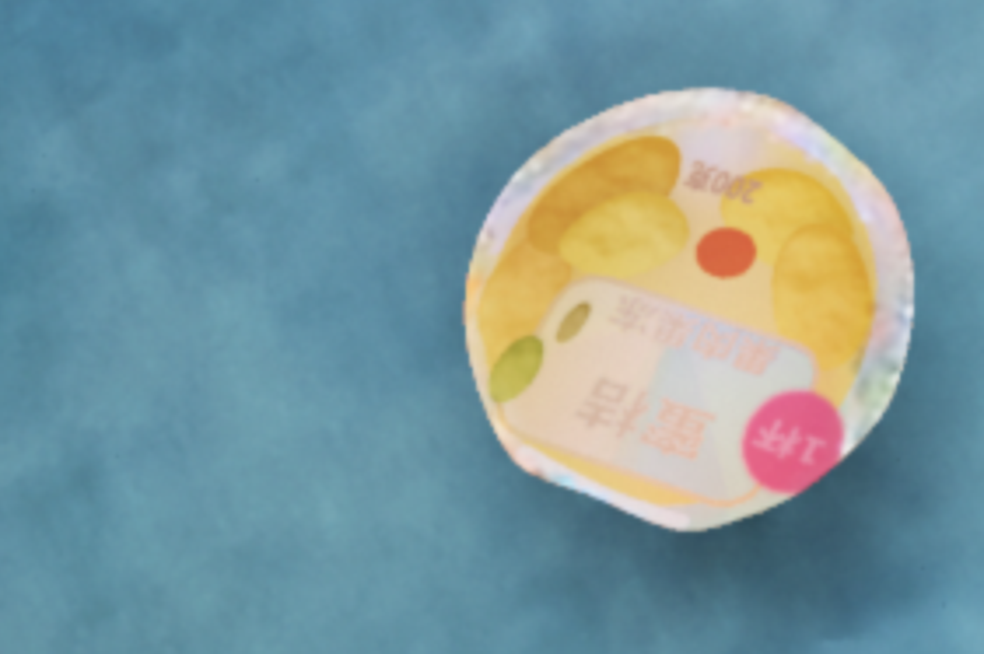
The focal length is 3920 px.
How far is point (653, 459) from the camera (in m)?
0.78
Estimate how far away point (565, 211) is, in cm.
79.9
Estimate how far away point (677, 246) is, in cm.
79.3
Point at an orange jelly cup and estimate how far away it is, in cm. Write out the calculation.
Position in the image: (653, 379)
Edges: (487, 220), (896, 383)
Span in pixels = sqrt((896 - 487)**2 + (383 - 220)**2) = 440 px
Actual span ~ 9.1 cm
Depth = focal length * actual span / span in pixels = 3920 * 9.1 / 440 = 81.1 cm
